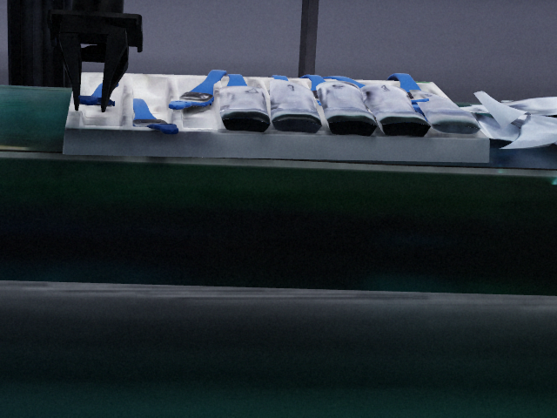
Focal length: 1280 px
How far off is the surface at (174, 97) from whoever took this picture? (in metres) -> 1.60 m
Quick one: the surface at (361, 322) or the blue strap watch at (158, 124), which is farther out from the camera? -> the blue strap watch at (158, 124)
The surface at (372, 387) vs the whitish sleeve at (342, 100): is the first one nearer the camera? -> yes
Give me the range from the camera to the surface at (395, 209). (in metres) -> 1.31 m
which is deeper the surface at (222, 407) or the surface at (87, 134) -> the surface at (87, 134)
